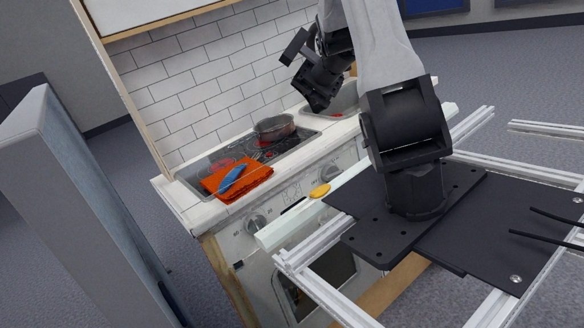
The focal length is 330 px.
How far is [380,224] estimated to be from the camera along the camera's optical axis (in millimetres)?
384

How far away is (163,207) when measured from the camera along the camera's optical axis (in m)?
2.013

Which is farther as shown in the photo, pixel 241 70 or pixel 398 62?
pixel 241 70

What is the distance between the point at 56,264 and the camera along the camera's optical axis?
178.9cm

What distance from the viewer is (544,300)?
90.4 cm

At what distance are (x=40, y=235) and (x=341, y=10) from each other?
48.5cm

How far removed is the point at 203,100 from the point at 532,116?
1.758 metres

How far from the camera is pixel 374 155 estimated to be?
13.87 inches

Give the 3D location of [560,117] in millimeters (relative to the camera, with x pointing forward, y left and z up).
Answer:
(1656, -1340, 235)

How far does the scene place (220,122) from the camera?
800 mm

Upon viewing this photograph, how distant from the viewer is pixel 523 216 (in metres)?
0.345

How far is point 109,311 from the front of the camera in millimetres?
328

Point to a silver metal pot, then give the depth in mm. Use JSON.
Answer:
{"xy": [278, 124], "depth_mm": 788}

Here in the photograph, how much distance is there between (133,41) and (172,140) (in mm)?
214

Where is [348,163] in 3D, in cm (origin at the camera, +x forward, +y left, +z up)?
(69.8, -11.9, 0.2)

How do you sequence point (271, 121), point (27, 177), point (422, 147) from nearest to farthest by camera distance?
point (27, 177) → point (422, 147) → point (271, 121)

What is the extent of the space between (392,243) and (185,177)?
46.8cm

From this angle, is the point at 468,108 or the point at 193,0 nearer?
the point at 193,0
